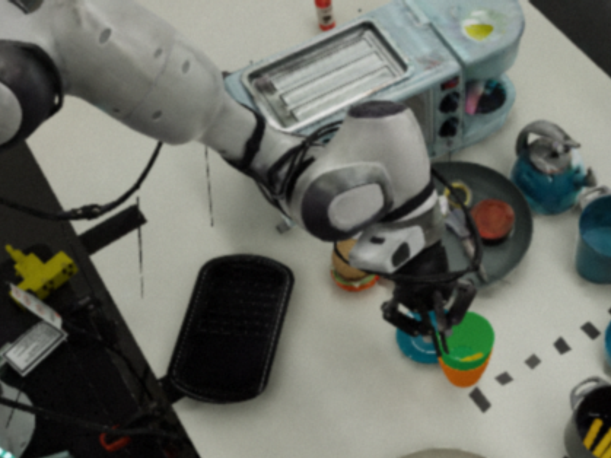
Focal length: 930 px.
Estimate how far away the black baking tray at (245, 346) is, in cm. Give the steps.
Physical span ≈ 15.2 cm
Edges: (185, 316), (278, 341)
Apparent span = √((278 − 185)² + (341 − 316)²) = 96 px
Depth = focal length × physical span ÷ apparent span = 930 × 15.2 ÷ 96 = 147.2 cm
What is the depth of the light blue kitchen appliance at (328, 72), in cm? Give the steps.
Physical span ≈ 23.1 cm
Edges: (256, 106), (395, 41)
Apparent span = √((395 − 256)² + (106 − 41)²) = 153 px
Depth = focal length × physical span ÷ apparent span = 930 × 23.1 ÷ 153 = 140.4 cm
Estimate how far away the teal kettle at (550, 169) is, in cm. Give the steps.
Physical span ≈ 14.6 cm
Edges: (522, 128), (574, 205)
Apparent span = √((574 − 522)² + (205 − 128)²) = 93 px
Depth = focal length × physical span ÷ apparent span = 930 × 14.6 ÷ 93 = 146.0 cm
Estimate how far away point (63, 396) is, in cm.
137.0
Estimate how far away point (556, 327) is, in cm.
136.3
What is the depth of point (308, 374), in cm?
137.3
